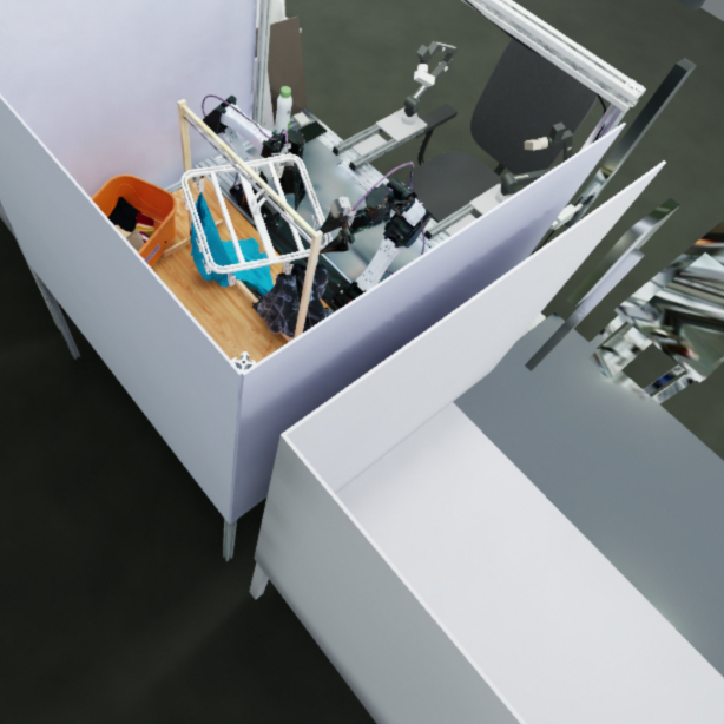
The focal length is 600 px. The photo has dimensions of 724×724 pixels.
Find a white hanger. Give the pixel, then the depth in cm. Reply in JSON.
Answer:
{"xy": [189, 202], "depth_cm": 162.2}

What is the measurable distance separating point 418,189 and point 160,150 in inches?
49.41

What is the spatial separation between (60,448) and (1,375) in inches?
18.82

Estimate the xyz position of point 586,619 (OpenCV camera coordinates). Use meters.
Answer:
(0.630, 0.743, 1.818)

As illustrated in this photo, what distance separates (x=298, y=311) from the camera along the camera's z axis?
182.4 centimetres

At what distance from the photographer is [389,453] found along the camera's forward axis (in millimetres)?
1941

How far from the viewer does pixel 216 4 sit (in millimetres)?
1900

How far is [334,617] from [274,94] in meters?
2.06

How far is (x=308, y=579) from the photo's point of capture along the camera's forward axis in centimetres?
130.3

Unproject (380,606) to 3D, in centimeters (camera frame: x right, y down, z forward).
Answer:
(2.6, 40.1, 98.3)

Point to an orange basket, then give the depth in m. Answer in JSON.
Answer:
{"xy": [130, 186], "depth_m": 2.094}

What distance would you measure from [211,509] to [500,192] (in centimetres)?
174.9

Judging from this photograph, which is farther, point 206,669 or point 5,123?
point 206,669

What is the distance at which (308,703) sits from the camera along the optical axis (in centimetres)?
219.2

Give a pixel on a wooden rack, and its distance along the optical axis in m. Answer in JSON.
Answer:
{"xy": [183, 125], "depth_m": 1.723}

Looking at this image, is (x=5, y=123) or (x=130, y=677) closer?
(x=5, y=123)

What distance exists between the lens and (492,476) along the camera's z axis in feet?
6.48

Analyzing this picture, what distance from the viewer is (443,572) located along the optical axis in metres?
1.79

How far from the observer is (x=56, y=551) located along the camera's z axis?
2.24 meters

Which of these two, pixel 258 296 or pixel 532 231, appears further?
pixel 258 296
